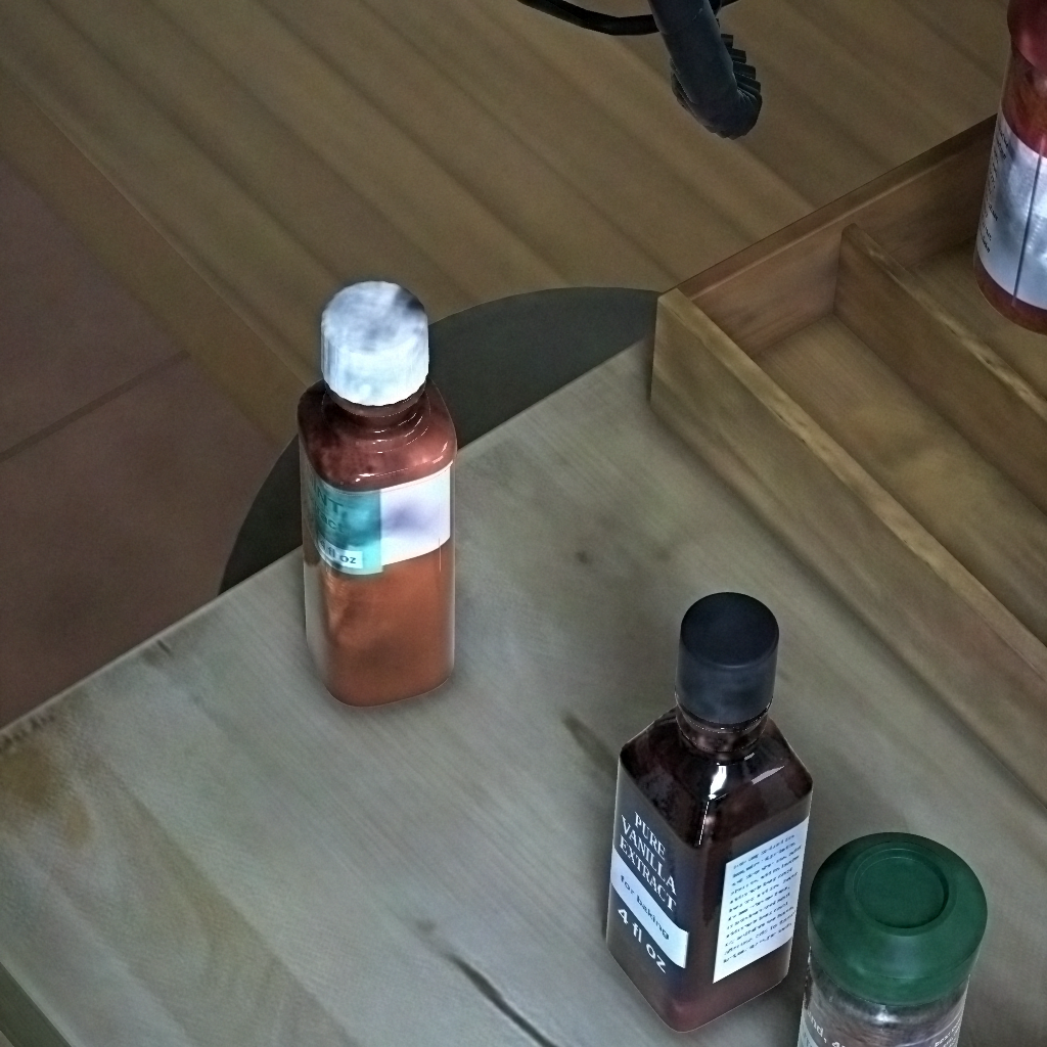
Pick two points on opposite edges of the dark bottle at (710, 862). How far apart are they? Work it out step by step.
Real size ≈ 5.0 cm
Opposite edges: (612, 852), (801, 872)
Size in the image = √((801 - 612)² + (872 - 852)²) = 190 px
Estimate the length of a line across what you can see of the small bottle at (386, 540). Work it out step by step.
Real size ≈ 4.4 cm
Opposite edges: (302, 545), (454, 537)
Size in the image = √((454 - 302)² + (545 - 537)²) = 152 px
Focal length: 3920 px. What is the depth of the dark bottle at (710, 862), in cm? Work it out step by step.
Depth = focal length · real size / size in the image = 3920 · 5.0 / 190 = 103.2 cm
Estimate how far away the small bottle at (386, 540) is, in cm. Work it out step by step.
Depth = focal length · real size / size in the image = 3920 · 4.4 / 152 = 113.5 cm
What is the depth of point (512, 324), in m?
1.629
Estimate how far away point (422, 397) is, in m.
1.059
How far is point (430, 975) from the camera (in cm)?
107.3
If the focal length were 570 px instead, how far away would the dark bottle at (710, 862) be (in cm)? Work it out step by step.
Depth = focal length · real size / size in the image = 570 · 5.0 / 190 = 15.0 cm
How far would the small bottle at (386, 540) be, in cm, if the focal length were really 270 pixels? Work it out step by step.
Depth = focal length · real size / size in the image = 270 · 4.4 / 152 = 7.8 cm
